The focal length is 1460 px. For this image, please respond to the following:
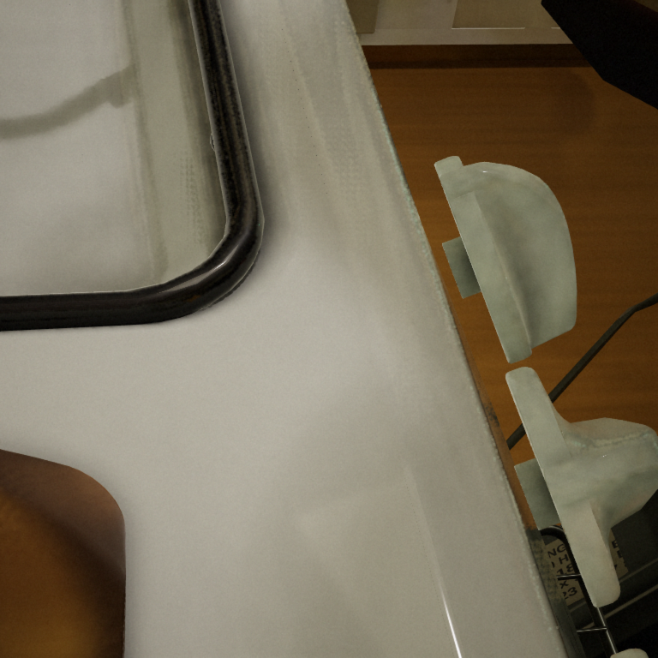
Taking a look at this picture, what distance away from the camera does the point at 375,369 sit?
233mm

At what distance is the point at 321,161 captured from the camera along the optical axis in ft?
0.894

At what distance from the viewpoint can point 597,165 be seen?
1900mm

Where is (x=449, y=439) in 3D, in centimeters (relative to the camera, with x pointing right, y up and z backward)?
(1.9, -1.7, -22.7)

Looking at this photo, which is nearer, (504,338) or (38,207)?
(38,207)

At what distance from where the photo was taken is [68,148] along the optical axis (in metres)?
0.309

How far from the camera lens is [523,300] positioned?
0.343m

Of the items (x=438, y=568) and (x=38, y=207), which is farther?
(x=38, y=207)

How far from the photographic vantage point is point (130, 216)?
0.293 metres

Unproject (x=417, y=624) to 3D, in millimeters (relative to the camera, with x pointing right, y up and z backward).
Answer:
(12, -40, -198)

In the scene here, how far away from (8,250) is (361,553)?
0.112 meters

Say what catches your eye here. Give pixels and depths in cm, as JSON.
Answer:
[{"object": "stove grate", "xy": [68, 309], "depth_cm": 23.6}]

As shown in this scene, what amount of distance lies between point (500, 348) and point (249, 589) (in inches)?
56.44

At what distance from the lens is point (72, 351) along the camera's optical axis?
0.754ft

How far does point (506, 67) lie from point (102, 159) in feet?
5.901

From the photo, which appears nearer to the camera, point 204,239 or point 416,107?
point 204,239

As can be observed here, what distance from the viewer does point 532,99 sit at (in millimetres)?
1996

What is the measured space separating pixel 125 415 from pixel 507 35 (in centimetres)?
185.1
